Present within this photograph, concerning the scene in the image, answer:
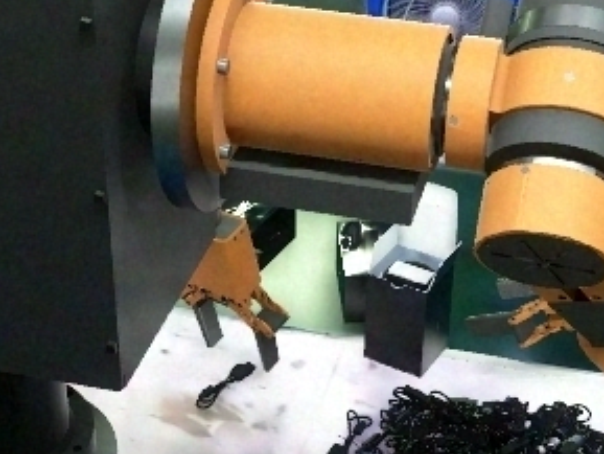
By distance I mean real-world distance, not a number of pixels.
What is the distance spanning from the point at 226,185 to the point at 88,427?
293 millimetres

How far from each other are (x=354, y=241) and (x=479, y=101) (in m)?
0.895

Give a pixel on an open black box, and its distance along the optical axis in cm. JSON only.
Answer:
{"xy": [391, 316], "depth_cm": 147.2}

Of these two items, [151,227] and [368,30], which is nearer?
[368,30]

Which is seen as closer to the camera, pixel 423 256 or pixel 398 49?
pixel 398 49

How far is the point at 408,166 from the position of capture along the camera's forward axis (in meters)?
0.742

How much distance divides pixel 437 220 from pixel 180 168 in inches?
30.33

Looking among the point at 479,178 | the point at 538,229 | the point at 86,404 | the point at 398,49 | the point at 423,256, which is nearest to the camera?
the point at 538,229

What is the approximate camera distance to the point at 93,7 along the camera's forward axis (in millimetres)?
674

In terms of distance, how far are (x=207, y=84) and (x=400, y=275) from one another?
77.7 centimetres

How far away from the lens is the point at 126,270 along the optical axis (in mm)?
779

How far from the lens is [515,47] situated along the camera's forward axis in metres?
0.732

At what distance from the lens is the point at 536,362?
152.0cm

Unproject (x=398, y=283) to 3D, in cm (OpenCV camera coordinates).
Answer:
(10.4, 6.1, 145.9)

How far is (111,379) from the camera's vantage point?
80.2 centimetres

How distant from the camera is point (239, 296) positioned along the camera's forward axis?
1385mm

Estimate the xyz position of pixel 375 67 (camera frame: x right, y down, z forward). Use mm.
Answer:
(39, -84, 717)

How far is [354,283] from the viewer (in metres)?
1.549
